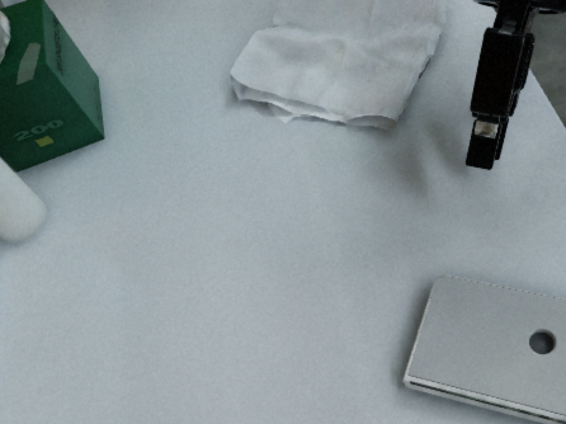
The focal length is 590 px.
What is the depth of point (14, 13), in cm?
62.6
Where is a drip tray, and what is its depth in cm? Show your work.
Location: (465, 358)
Edge pixels: (530, 419), (560, 297)
Size in pixels = √((560 − 530)² + (419 − 297)²) = 126 px
Physical size ≈ 10.0 cm
Depth = focal length × physical size ÷ size in pixels = 590 × 10.0 ÷ 126 = 46.8 cm
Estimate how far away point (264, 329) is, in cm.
51.9
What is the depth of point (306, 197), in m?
0.58
